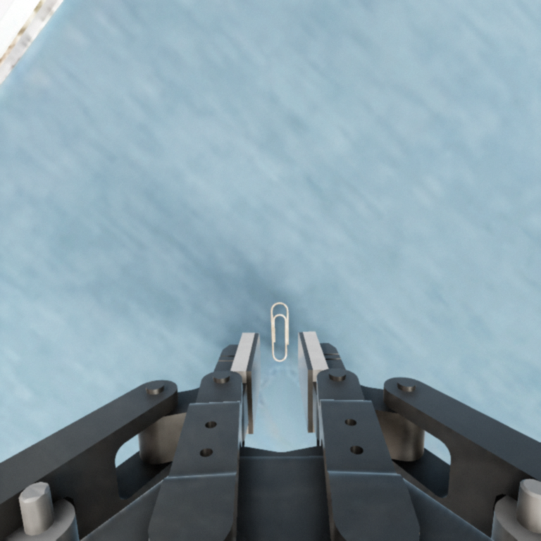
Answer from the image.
Going by depth from the camera, is the point at column 499, row 288 the nearer one relative to the point at column 382, row 442? Return a boolean.

False

Give the depth of the point at column 275, row 239 relative to the camera.

Approximately 16.4 cm.

Please tell me the depth of the point at column 442, row 83 as seen from the camera.

Roughly 15.1 cm.

Check the photo: how much farther is the point at column 432, row 361 than the point at column 86, row 9?

Roughly 2.6 cm farther from the camera.

In this image, is the point at column 472, row 75 over 24 cm away from the camera? Return a boolean.

False

Now find how far the point at column 275, row 239 is from the point at column 86, row 9.

Straight line: 11.5 cm.

